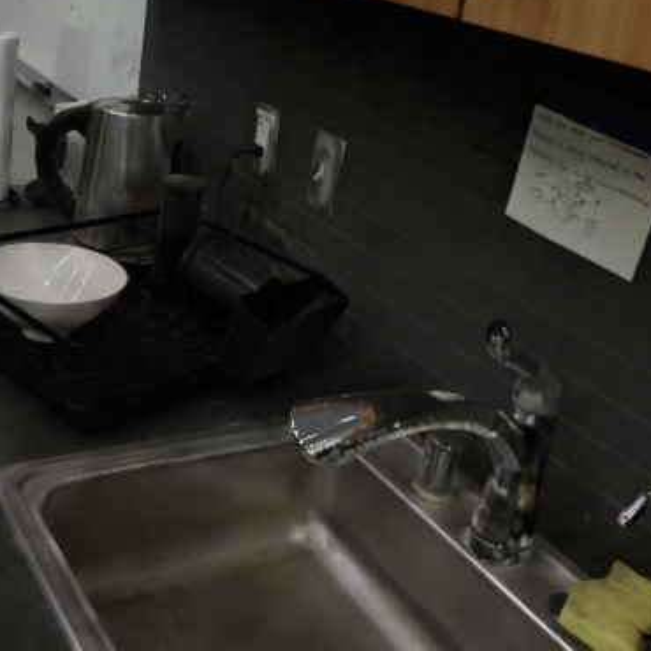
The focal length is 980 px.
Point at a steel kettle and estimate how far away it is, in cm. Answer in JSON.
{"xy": [118, 176], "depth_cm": 148.8}
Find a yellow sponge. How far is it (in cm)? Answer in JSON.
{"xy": [609, 604], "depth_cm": 86.1}
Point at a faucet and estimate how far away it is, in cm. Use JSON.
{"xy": [537, 379], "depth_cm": 89.0}
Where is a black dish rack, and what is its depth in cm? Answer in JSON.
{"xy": [108, 387], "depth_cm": 113.6}
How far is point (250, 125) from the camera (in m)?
1.557
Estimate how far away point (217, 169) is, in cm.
165.7
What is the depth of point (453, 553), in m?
0.966
